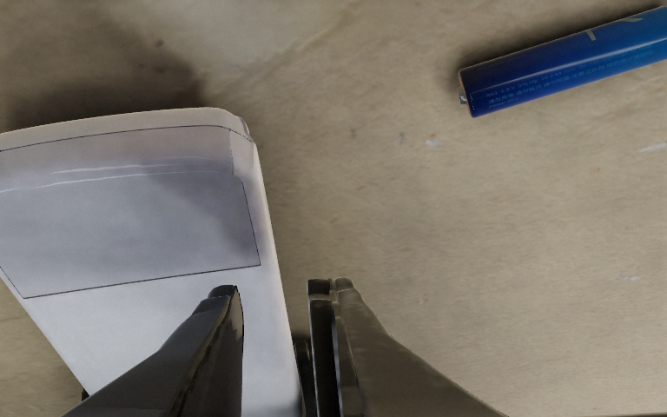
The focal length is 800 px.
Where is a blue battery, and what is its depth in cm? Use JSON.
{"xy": [584, 63], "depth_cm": 15.7}
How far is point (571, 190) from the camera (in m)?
0.202
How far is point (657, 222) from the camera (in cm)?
21.7
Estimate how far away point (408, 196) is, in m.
0.195
